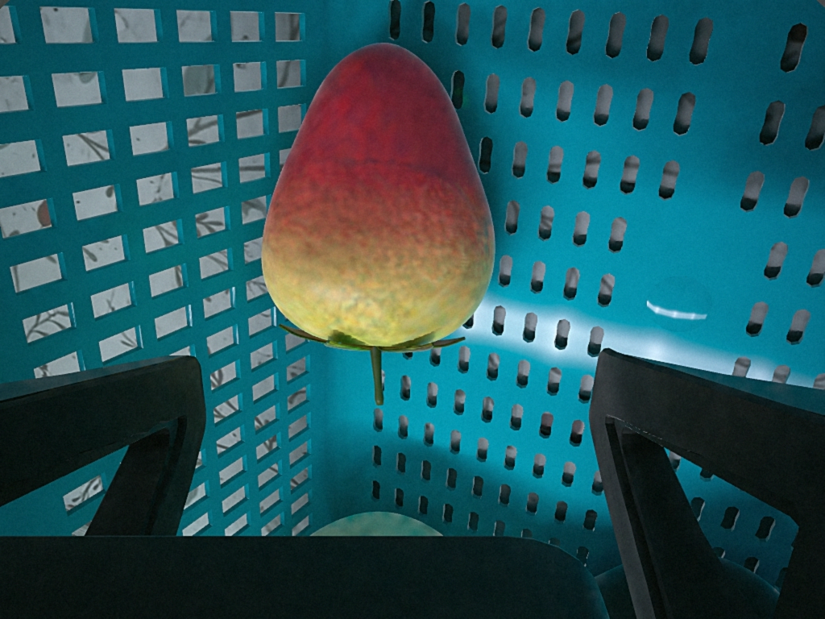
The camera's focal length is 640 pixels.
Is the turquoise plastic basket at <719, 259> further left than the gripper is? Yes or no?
No

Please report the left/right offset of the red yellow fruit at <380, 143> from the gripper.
Left by 4 mm

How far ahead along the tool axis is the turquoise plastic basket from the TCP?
About 46 mm

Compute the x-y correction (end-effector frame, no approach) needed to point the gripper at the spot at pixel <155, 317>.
Left by 55 mm, up by 1 mm

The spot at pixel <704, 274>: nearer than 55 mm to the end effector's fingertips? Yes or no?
No

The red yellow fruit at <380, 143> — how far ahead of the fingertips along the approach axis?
About 38 mm

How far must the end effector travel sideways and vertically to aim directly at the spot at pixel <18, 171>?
Left by 141 mm, up by 13 mm

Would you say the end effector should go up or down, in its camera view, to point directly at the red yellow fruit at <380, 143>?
Up

